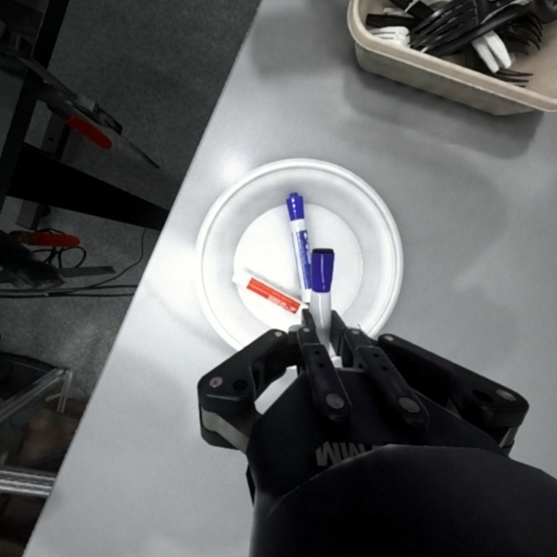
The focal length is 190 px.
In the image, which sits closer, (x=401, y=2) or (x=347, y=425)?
(x=347, y=425)

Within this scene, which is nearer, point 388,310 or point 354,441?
point 354,441

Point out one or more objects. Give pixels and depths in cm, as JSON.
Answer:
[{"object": "black plastic fork", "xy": [530, 26], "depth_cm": 18.6}, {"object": "white plastic utensil", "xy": [489, 41], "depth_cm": 18.7}, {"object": "red marker", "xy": [246, 278], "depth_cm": 21.6}]

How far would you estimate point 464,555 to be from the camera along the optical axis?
2.4 centimetres

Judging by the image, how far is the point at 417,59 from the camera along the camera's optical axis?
6.57 inches

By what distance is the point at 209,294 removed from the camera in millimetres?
209

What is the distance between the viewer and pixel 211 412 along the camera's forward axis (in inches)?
2.98

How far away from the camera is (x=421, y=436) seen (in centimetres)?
6.3

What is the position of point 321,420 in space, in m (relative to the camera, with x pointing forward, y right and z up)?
(0.065, 0.014, -0.047)

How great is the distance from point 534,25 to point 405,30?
0.409 feet

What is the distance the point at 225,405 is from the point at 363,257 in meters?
0.21

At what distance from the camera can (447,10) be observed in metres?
0.17

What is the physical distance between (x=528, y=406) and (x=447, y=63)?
0.837 ft

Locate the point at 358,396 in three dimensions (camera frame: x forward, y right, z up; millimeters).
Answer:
(77, 31, -47)

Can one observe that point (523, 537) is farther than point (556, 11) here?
No

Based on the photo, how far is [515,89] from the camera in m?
0.17

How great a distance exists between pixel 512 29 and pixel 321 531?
1.254 feet

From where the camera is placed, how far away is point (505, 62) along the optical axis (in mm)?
191
